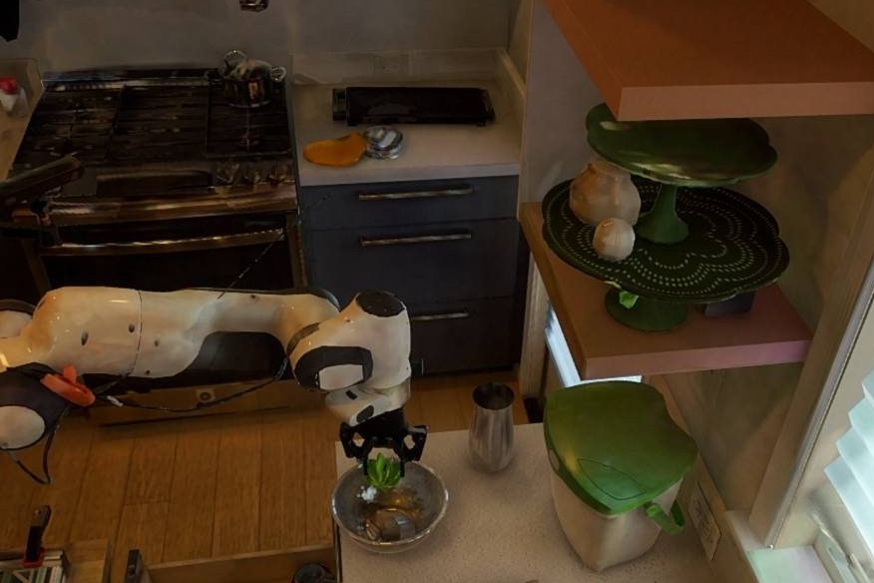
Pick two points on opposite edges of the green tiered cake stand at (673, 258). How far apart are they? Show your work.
Physical span ≈ 28.5 cm
Edge pixels: (551, 251), (788, 265)
Span in the image = sqrt((788 - 551)^2 + (265 - 251)^2) = 237 px
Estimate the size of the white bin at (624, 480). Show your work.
Physical span ≈ 29.8 cm
Edge pixels: (594, 381), (649, 548)
Span in the image = sqrt((649 - 594)^2 + (548 - 381)^2) = 176 px
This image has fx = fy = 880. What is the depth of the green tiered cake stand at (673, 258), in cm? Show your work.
Depth = focal length * physical span / span in the image = 880 * 28.5 / 237 = 105.8 cm
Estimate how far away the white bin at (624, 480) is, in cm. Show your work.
Depth = focal length * physical span / span in the image = 880 * 29.8 / 176 = 149.0 cm
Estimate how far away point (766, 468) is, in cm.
132.8
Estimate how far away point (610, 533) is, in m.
1.405
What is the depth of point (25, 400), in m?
1.022
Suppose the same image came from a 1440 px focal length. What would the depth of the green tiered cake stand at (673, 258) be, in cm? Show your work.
Depth = focal length * physical span / span in the image = 1440 * 28.5 / 237 = 173.2 cm
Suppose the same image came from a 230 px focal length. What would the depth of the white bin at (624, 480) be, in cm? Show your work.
Depth = focal length * physical span / span in the image = 230 * 29.8 / 176 = 38.9 cm
